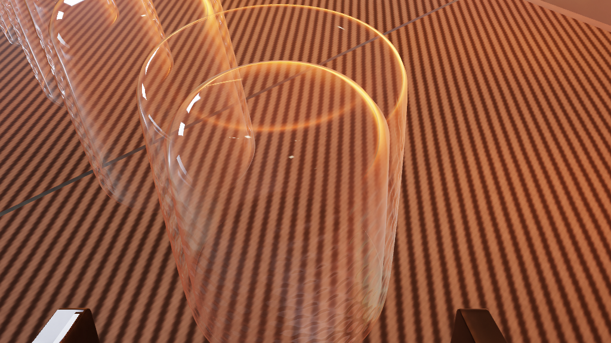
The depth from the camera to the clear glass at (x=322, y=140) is 7 cm.
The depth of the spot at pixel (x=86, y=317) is 9 cm.
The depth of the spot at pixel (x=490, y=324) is 9 cm.
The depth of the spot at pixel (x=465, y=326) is 9 cm.
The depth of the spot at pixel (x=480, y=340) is 9 cm.
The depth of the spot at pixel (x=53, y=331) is 9 cm.
